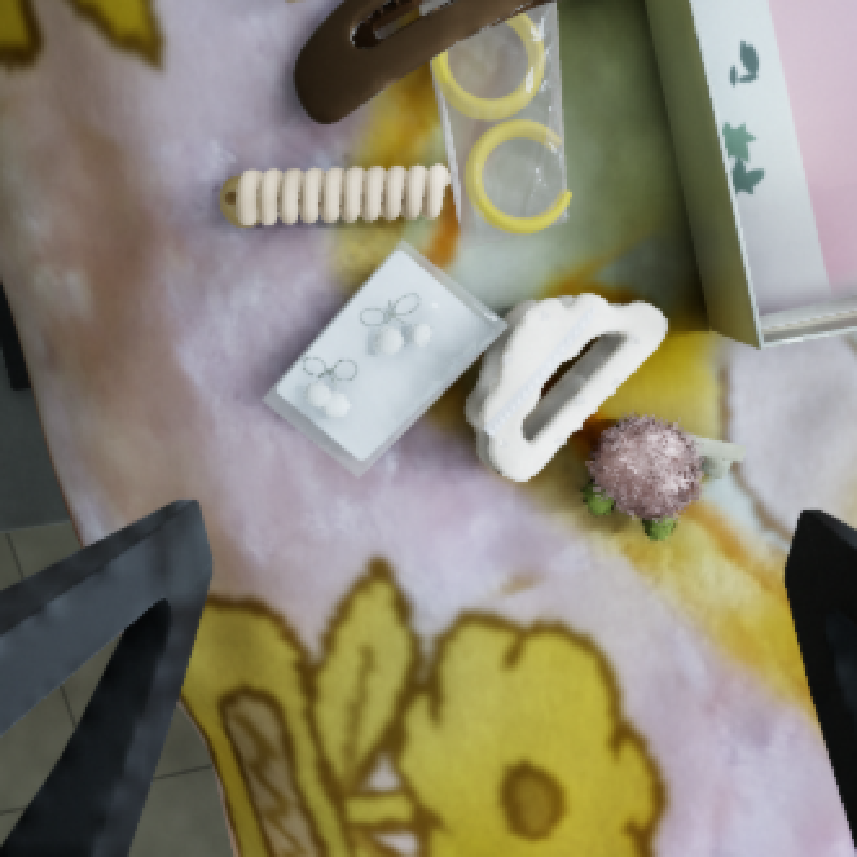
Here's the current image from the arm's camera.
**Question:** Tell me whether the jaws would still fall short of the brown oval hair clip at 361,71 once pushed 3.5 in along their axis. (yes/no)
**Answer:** Yes.

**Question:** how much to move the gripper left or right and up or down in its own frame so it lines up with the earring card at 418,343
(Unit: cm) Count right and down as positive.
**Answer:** -2.8, 3.4

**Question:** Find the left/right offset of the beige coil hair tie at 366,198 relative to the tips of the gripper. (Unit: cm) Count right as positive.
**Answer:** -4.3

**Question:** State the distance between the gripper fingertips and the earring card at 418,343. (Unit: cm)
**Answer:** 13.9

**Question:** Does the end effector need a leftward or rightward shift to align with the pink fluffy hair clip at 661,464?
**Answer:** right

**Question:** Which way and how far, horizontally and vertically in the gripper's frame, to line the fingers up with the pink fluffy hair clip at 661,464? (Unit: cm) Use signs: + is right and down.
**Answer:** 5.3, 7.1

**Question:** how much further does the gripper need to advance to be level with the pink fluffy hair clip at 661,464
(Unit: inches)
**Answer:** 4.6

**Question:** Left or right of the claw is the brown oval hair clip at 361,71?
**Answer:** left

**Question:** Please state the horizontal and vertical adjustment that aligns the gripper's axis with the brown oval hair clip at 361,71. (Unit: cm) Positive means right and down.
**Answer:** -4.3, -4.5

